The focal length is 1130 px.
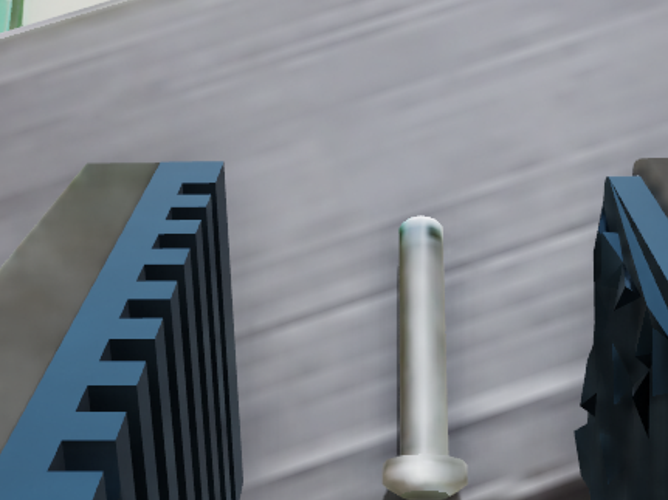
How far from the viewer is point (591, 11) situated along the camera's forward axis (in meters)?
0.118

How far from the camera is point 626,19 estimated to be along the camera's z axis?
118 millimetres

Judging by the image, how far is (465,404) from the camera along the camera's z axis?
0.104 meters

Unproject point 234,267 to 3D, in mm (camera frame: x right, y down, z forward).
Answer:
(-10, 2, 110)

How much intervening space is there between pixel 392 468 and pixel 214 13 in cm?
5.3

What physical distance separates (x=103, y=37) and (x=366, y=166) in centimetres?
3.2

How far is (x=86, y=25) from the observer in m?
0.121

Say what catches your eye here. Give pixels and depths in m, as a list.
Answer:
- bolt [419,376]: 0.100 m

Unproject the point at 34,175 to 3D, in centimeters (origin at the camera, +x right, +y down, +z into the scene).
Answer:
(-3.0, -0.8, 11.4)

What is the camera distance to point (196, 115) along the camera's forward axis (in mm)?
116

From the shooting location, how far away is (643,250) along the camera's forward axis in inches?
2.38

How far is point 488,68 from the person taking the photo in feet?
0.382

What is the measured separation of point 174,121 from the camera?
0.380ft
